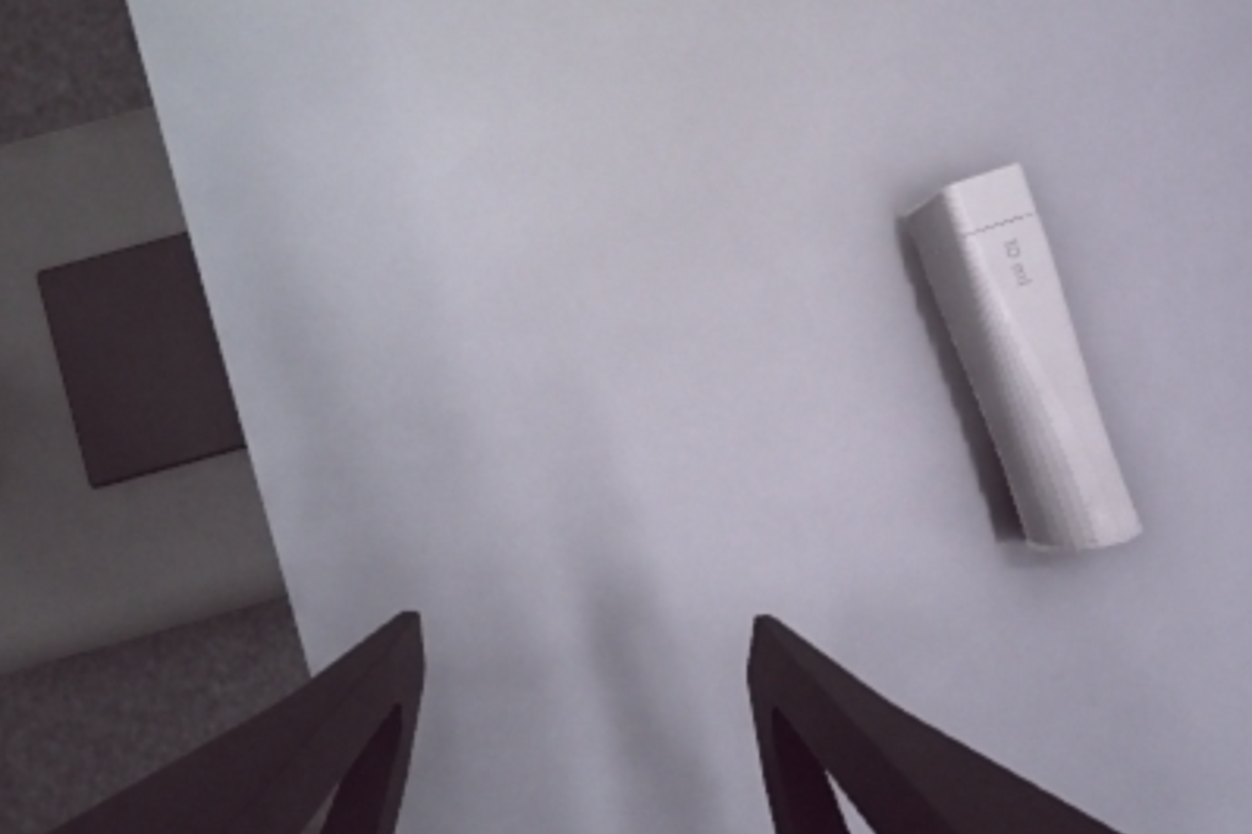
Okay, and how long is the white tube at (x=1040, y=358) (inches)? about 2.4in
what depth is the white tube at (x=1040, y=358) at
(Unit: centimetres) about 14.9cm
